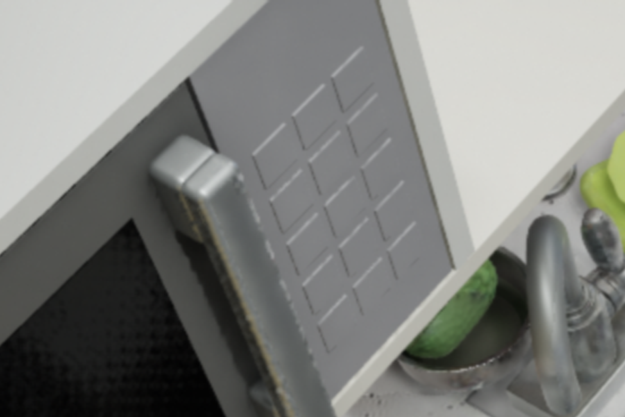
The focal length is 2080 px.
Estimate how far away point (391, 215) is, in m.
0.854
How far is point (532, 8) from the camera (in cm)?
100.4
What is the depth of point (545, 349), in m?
1.044
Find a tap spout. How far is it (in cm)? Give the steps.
Location: (552, 240)
Edges: (555, 217), (555, 411)
Apparent size = 411 - 217 = 194 px
Actual size ≈ 10.1 cm
Depth = focal length × actual size / apparent size = 2080 × 10.1 / 194 = 108.3 cm
